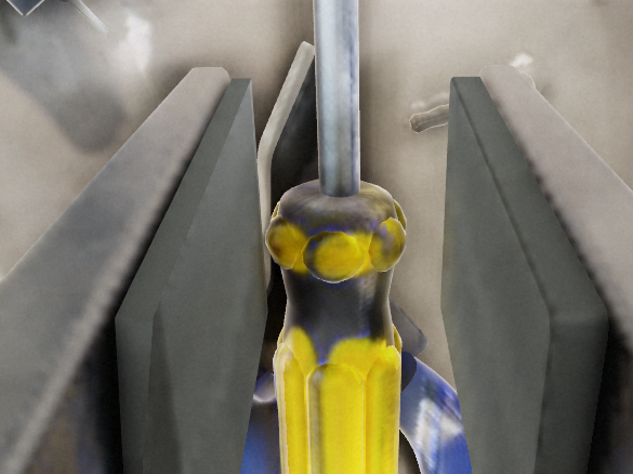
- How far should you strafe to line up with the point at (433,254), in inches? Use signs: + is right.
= 0.5
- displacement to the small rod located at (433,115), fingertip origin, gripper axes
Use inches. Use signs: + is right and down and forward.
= (0.4, -0.2, 0.8)
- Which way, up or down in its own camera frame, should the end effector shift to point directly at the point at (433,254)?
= down
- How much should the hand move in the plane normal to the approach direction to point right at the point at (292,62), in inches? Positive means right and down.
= (-0.3, -0.5)
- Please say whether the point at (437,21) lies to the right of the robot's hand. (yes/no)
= Yes.
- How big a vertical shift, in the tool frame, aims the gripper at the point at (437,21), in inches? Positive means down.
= -0.6
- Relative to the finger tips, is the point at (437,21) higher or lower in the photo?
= Higher.
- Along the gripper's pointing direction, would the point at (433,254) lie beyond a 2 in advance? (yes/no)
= No.
